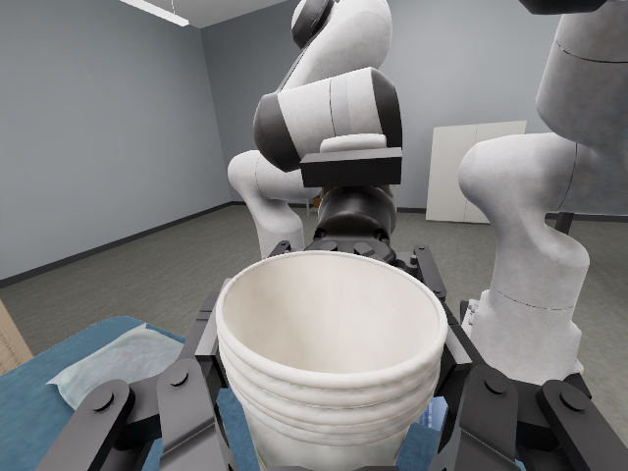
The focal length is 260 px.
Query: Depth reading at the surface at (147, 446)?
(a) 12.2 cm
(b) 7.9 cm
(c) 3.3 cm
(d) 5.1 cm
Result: b
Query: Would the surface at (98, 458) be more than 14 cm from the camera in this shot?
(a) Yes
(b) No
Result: b
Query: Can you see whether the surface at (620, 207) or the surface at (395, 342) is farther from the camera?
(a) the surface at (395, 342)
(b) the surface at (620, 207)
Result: b
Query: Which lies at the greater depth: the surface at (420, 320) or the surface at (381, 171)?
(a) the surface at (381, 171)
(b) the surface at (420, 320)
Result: a
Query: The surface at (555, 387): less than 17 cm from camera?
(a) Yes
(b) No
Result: a
